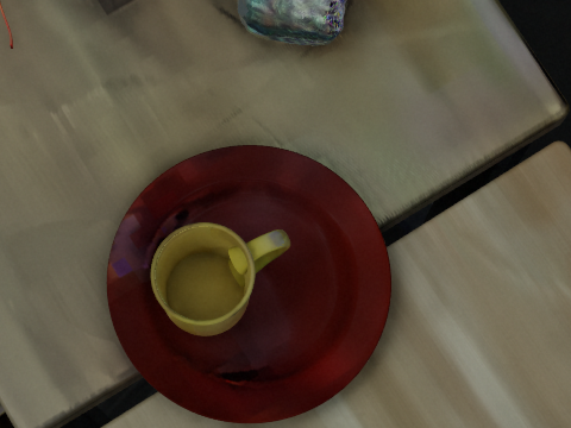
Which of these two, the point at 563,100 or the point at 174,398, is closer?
the point at 174,398

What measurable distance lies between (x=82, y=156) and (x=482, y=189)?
38.1cm

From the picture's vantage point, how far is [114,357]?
56.00 inches

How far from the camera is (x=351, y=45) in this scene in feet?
4.895

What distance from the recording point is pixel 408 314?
1435 millimetres

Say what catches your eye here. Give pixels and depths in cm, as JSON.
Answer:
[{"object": "yellow mug", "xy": [194, 288], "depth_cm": 142.2}]

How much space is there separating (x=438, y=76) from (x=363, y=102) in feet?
0.253

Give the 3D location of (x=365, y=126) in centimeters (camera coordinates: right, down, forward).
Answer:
(7.7, -8.4, 147.4)

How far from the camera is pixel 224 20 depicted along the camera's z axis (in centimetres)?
149.6

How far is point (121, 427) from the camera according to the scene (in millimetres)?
1407

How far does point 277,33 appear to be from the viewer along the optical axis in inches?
56.94

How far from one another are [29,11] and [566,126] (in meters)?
1.191

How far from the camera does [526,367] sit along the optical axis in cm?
142.5

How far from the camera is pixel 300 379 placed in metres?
1.399

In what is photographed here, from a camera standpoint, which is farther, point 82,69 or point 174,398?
point 82,69

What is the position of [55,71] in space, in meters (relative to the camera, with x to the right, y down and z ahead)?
(-0.222, -0.137, 1.482)

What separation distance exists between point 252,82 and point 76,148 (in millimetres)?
180

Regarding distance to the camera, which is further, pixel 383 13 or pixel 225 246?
pixel 383 13
